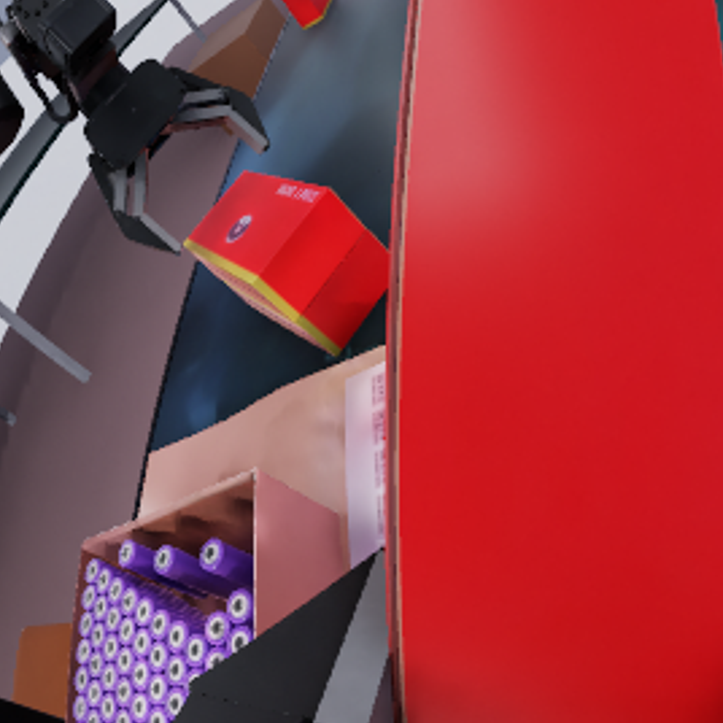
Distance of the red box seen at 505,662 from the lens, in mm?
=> approximately 73 mm
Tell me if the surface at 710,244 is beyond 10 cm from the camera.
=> no
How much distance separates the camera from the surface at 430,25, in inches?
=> approximately 3.0 in
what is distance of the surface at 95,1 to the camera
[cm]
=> approximately 32.1 cm
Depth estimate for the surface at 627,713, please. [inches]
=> approximately 2.7 in
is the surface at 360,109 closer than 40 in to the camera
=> yes
